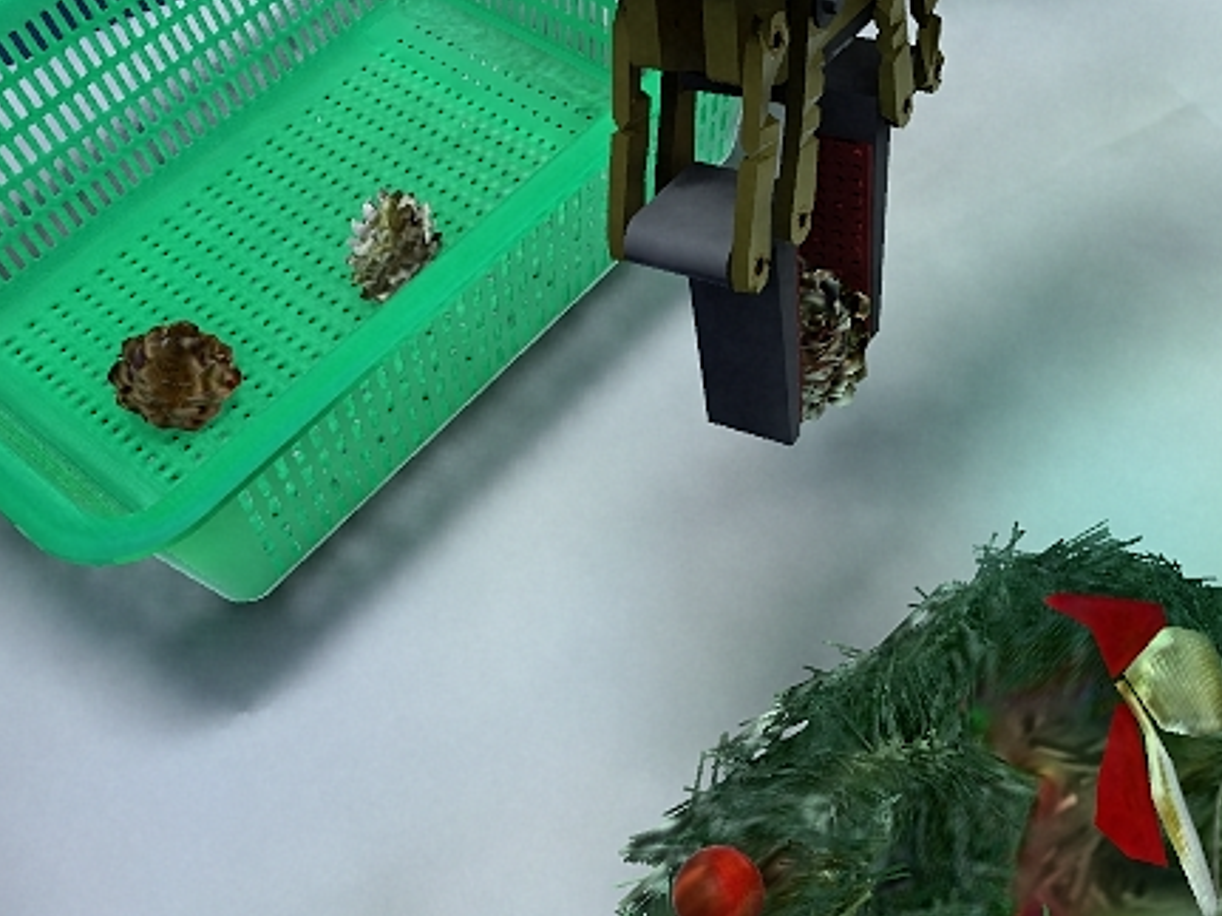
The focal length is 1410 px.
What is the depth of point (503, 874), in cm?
43.3
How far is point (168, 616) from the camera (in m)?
0.496
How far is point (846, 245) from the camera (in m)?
0.352
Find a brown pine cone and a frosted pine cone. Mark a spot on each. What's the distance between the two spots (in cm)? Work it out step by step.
Brown pine cone: pixel (163, 389), depth ≈ 52.8 cm
Frosted pine cone: pixel (401, 256), depth ≈ 55.6 cm
Difference across the image ≈ 9.8 cm
Depth difference = 55.6 - 52.8 = 2.8 cm
Straight-line distance = sqrt(difference across the image^2 + depth difference^2) = sqrt(9.8^2 + 2.8^2) = 10.2 cm
